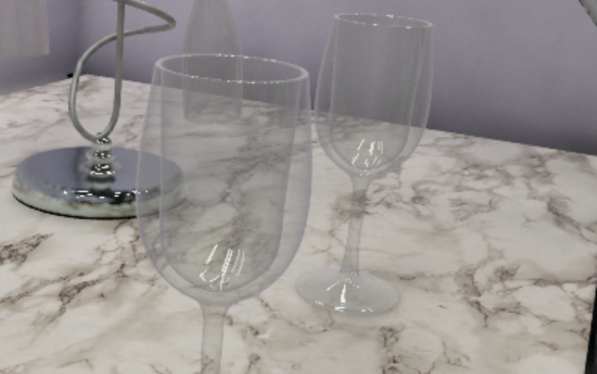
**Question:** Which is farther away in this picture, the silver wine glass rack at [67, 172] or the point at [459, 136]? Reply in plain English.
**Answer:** The point at [459, 136] is further.

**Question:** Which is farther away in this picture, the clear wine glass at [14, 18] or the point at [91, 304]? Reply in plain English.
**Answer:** The clear wine glass at [14, 18] is further.

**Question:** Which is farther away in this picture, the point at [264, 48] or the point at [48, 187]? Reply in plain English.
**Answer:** The point at [264, 48] is further.

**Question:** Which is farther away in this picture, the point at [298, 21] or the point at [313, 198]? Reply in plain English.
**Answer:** The point at [298, 21] is further.

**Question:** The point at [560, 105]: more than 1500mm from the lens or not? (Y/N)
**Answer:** N

